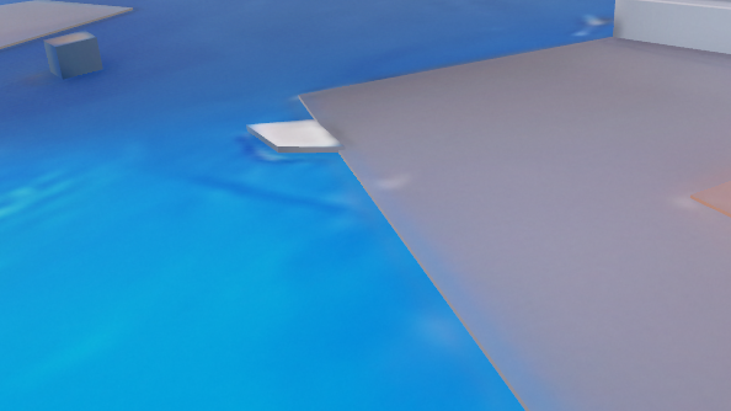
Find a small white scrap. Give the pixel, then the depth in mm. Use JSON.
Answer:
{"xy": [294, 135], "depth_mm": 312}

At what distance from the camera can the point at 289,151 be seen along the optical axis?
30.3 cm

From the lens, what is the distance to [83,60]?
0.43 m

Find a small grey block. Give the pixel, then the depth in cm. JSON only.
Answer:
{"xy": [79, 51], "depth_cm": 42.7}

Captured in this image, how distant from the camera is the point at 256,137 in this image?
1.053ft

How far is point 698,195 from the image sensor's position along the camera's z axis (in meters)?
0.24

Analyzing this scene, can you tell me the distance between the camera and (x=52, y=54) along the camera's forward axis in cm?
42.8

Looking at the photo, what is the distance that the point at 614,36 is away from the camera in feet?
1.30

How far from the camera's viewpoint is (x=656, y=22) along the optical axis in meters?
0.38
